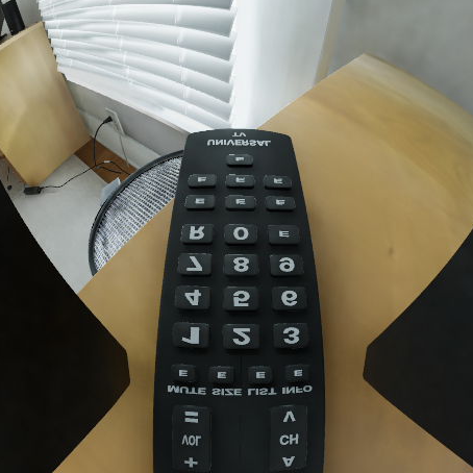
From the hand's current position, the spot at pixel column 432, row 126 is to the right.
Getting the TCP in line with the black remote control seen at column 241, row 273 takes 0.00 m to the left and 0.03 m up.
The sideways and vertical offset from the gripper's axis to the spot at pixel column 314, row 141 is 0.05 m to the right and 0.10 m up.
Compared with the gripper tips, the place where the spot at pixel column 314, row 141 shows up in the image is higher.
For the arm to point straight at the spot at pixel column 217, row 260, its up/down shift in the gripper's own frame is 0.03 m up.
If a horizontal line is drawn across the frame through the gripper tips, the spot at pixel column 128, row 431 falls below it.
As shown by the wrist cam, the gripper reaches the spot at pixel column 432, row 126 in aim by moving up.
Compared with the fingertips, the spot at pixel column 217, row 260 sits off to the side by 0.01 m to the left.
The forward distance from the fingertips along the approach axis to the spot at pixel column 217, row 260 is 0.01 m.
